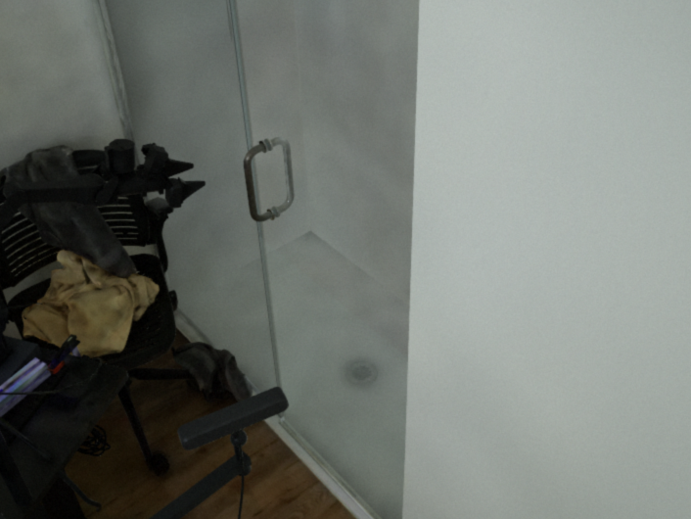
point 200,343 or point 550,283 nearer to camera
Format: JSON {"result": "point 550,283"}
What's the 3D distance point 550,283 to the black office chair seen at 151,232 (feet)? A rough figure will do. Format: JSON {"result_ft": 6}
how far the yellow cloth garment seen at 95,321 from point 246,391
Use feet. A rough figure will do. Format: JSON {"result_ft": 2}
How much distance separates the camera from the yellow cloth garment seen at 95,321 (feet)? A rough figure will do. Format: JSON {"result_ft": 8}
Judging from the image, how far is point 44,384 from point 539,49 (feet)? A rough figure will do. Format: JSON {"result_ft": 5}
How much distance lies between point 200,343 and point 75,348, point to point (feet)? A rough figure will do. Format: JSON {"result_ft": 3}
I'm checking: the black office chair seen at 151,232 further than 7 ft from the camera? Format: JSON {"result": true}
What's the distance from my viewpoint to point 255,451 (feet)? A rough figure will do. Format: JSON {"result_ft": 9}
